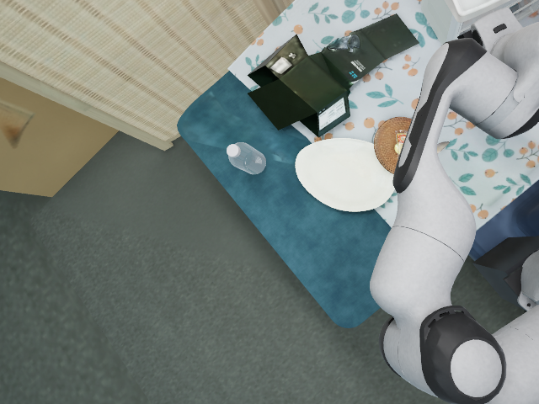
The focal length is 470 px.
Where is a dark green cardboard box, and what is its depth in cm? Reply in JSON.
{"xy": [322, 84], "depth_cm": 113.7}
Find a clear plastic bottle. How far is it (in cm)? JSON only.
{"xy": [253, 157], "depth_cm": 114.3}
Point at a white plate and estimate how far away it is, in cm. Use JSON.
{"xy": [340, 168], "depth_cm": 120.2}
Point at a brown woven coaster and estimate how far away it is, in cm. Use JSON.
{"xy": [381, 141], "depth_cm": 115.7}
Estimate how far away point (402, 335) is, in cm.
65.5
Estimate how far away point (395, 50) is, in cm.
118.4
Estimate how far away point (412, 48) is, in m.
1.18
